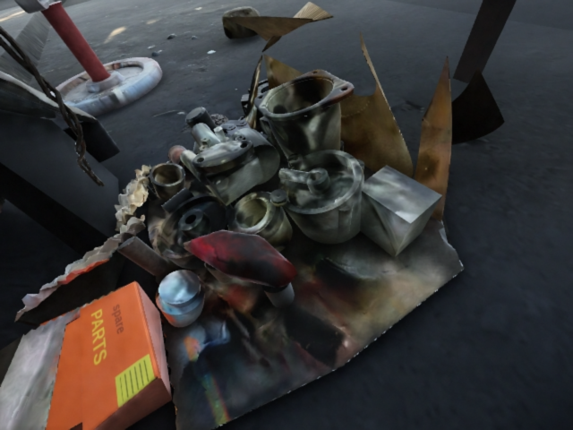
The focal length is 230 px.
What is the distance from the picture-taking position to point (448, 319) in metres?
0.147

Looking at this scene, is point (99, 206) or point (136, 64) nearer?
point (99, 206)

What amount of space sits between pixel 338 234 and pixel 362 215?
0.071ft

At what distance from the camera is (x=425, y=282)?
152 millimetres

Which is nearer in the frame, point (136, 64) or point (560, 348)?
point (560, 348)

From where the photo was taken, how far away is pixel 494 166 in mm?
215

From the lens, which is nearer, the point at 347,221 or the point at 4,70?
the point at 347,221

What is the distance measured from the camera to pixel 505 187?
199 millimetres

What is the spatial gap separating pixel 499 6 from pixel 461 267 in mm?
291

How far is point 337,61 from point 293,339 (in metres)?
0.440

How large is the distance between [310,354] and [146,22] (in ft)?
3.863

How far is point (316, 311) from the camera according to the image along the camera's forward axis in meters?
0.150

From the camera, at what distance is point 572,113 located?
0.242m

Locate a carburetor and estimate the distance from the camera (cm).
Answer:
(245, 152), 17.3 cm

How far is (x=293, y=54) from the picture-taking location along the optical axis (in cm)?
45.4

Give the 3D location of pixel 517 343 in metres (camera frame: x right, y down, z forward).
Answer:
(0.134, 0.074, 0.134)

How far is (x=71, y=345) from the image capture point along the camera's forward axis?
0.404 ft

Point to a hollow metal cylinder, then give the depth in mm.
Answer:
[305, 126], 165 mm

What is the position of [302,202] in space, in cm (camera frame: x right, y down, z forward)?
(1.1, -0.9, 16.7)
